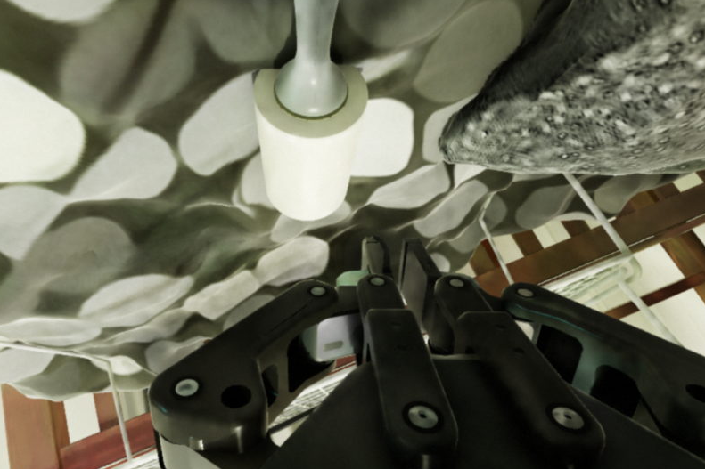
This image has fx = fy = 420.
In the photo, does the white lint roller near (x=328, y=112) appear to the left of the hand?
(A) No
(B) Yes

(B) Yes

How far left or right of the fingertips is the surface at (x=129, y=50)?
(A) left 10.6 centimetres
(B) right 10.6 centimetres

(A) left 10.6 centimetres

In this image, how far are the gripper's fingertips from the surface at (x=356, y=184)?
(A) 14.8 centimetres
(B) 21.0 centimetres
(C) 29.8 centimetres
(D) 42.2 centimetres

(B) 21.0 centimetres

Give me the fingertip distance to the surface at (x=388, y=41).
(A) 12.3 centimetres
(B) 2.6 centimetres
(C) 5.7 centimetres

(A) 12.3 centimetres

Robot, how far forward along the approach axis is the white lint roller near (x=328, y=112) from your fingertips?
(A) 6.7 centimetres
(B) 3.3 centimetres

(A) 6.7 centimetres

